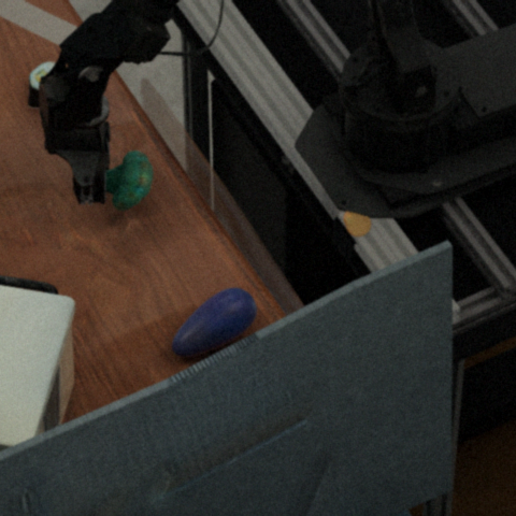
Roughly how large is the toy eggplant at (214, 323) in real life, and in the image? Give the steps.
Physical size ~ 8.0 cm
Opposite edges: (173, 351), (253, 297)
Size in the image = sqrt((253 - 173)**2 + (351 - 297)**2) = 97 px
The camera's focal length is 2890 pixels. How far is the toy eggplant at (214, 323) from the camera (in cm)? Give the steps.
Depth = focal length * physical size / size in the image = 2890 * 8.0 / 97 = 238.4 cm
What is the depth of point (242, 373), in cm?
226.4
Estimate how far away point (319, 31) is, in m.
2.617
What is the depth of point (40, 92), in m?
2.363
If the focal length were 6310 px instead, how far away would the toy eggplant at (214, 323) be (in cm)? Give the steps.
Depth = focal length * physical size / size in the image = 6310 * 8.0 / 97 = 520.4 cm
